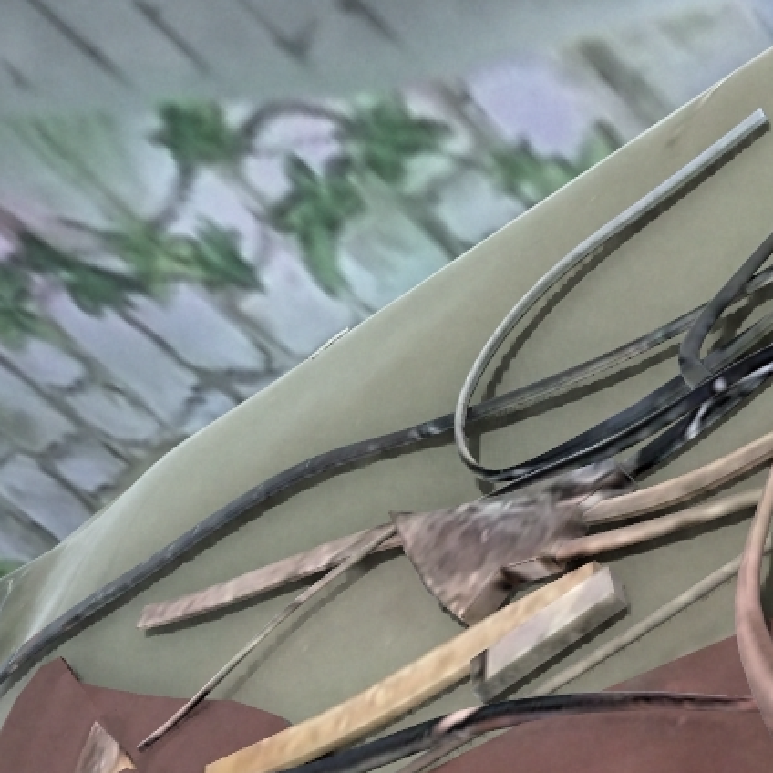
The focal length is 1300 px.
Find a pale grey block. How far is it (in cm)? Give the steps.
Location: (567, 615)
Endpoints: (472, 684), (621, 582)
Apparent span = sqrt((621 - 472)^2 + (684 - 582)^2) = 181 px
Real span: about 3.2 cm
Depth = focal length * real span / apparent span = 1300 * 3.2 / 181 = 23.0 cm
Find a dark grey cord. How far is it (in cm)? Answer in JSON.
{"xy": [247, 504], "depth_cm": 33.4}
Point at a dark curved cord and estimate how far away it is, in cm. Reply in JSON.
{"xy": [679, 385], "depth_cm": 24.2}
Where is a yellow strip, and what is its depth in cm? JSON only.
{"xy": [412, 677], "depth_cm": 24.2}
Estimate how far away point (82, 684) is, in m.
0.35
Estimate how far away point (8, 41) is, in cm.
40.3
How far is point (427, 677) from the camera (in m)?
0.24
